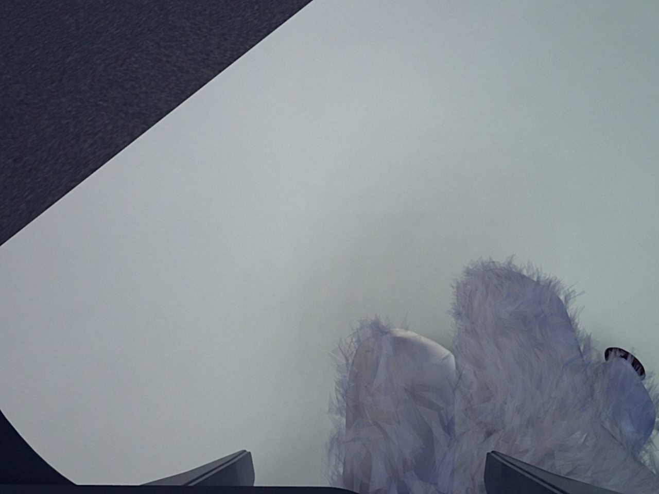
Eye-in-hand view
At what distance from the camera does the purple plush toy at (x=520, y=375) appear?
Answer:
21.5 centimetres.
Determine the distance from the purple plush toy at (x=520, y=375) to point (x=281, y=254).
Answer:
19.2 centimetres.
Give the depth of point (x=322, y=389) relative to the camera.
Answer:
31.5 centimetres.
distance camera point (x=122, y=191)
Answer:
40.7 centimetres.
